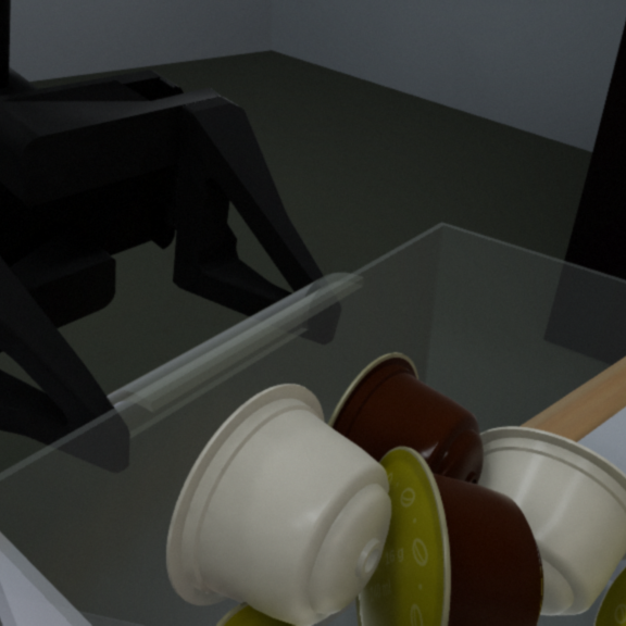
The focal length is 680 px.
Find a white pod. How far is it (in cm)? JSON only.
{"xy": [313, 497], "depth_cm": 13.9}
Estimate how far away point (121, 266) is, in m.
1.606
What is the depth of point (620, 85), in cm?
111.3
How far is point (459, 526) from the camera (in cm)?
14.4
